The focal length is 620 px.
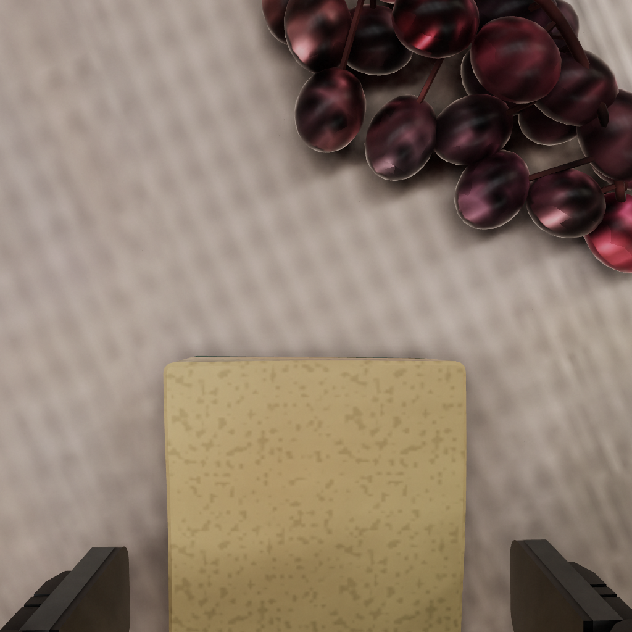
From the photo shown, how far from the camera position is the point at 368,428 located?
13.5 centimetres

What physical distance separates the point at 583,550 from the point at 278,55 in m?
0.157

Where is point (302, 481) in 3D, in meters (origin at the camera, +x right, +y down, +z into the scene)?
(-0.003, 0.036, 0.135)

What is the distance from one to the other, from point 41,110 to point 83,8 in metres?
0.029

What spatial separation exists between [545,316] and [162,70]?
0.122 metres

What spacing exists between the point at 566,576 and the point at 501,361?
62 millimetres

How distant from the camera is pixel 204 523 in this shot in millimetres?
135

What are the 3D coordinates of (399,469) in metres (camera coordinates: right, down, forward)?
(0.018, 0.034, 0.135)

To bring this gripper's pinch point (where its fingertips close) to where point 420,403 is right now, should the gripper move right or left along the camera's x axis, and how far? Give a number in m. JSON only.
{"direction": "right", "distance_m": 0.022}

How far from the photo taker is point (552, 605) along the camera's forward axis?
0.374ft

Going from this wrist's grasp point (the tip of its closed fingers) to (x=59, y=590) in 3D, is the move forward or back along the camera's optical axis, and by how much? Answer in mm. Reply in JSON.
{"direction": "back", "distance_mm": 30}

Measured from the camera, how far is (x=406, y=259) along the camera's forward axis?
0.543ft

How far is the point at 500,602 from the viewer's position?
0.556ft

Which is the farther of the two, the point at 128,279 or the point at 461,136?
the point at 128,279

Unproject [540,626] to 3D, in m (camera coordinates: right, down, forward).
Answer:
(0.044, 0.060, 0.120)

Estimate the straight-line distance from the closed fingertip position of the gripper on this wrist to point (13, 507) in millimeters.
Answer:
86

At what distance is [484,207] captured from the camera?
0.486 ft

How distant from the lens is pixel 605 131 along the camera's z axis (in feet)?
0.450

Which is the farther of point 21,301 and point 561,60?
point 21,301

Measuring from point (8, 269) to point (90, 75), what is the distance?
0.056 metres

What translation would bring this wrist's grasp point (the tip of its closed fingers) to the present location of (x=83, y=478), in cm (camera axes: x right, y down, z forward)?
(-6.4, -1.6, 2.3)

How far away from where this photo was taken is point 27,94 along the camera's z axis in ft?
0.534

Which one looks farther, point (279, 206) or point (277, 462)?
point (279, 206)

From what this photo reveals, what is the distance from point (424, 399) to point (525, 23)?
0.269 feet

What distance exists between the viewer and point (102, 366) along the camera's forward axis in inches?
6.52
